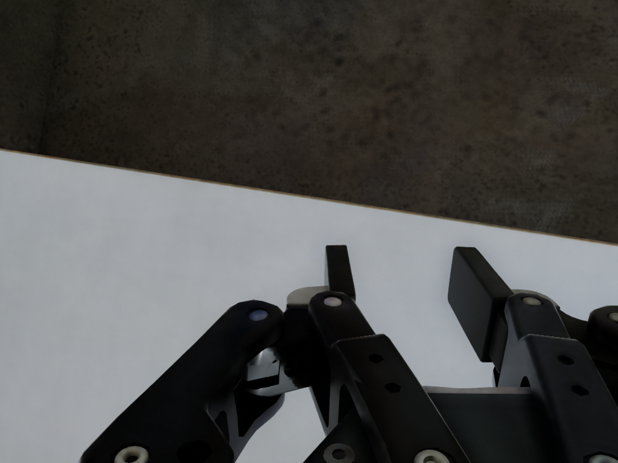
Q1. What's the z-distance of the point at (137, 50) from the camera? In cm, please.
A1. 68.8 centimetres

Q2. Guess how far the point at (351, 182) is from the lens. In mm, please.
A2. 618 millimetres

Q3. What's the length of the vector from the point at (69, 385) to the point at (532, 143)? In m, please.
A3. 0.535 metres

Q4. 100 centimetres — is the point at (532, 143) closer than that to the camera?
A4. Yes

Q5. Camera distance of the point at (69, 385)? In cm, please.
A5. 24.6 centimetres

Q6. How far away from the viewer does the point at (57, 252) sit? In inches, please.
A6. 9.8 inches

